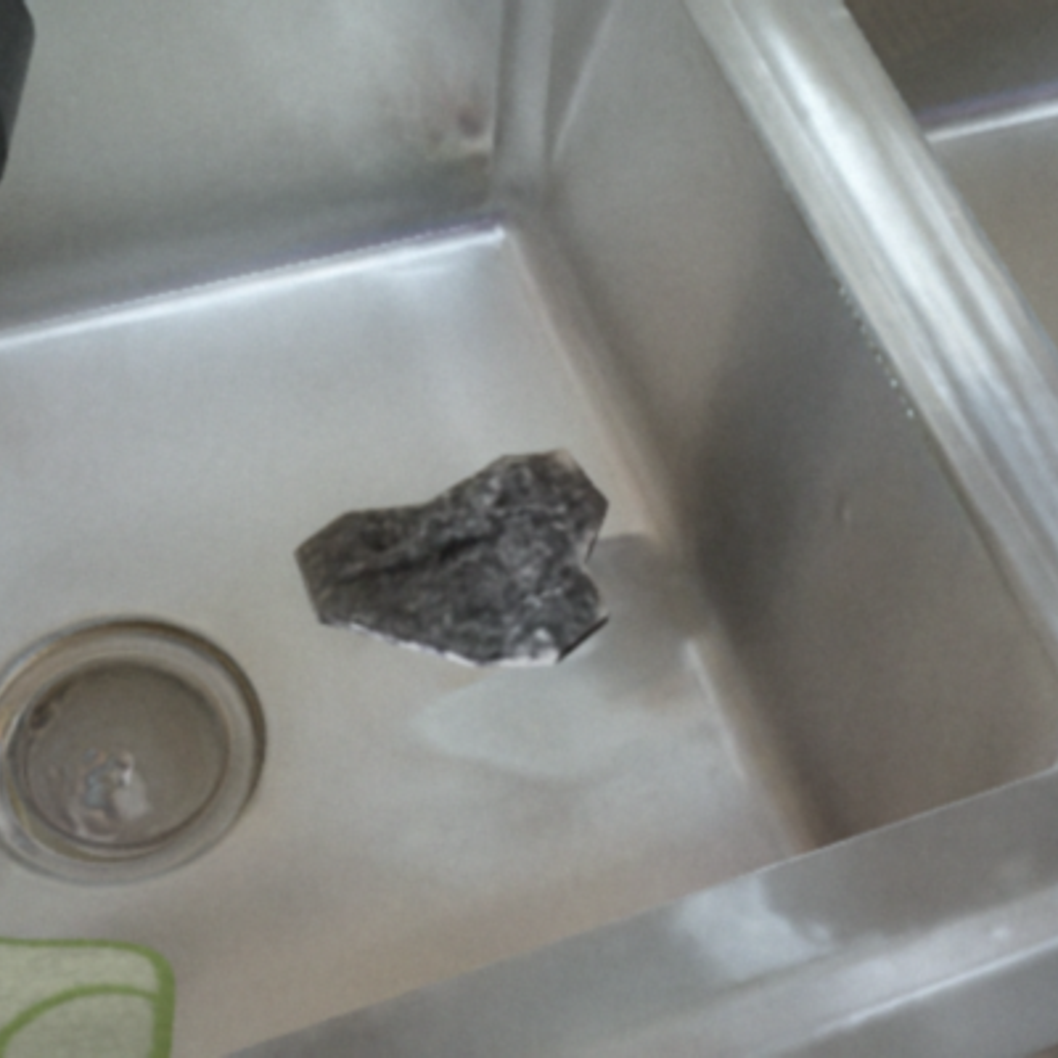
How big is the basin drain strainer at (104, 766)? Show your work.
Real span ≈ 8.5 cm
Opposite edges: (44, 827), (198, 674)
Apparent span = sqrt((198 - 44)^2 + (827 - 674)^2) = 217 px
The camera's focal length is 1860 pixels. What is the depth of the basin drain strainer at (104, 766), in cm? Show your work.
Distance = focal length * real span / apparent span = 1860 * 8.5 / 217 = 72.9 cm
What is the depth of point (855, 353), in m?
0.570
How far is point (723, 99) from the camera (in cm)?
61.4
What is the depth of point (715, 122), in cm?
62.6
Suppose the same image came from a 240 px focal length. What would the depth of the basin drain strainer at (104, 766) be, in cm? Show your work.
Distance = focal length * real span / apparent span = 240 * 8.5 / 217 = 9.4 cm
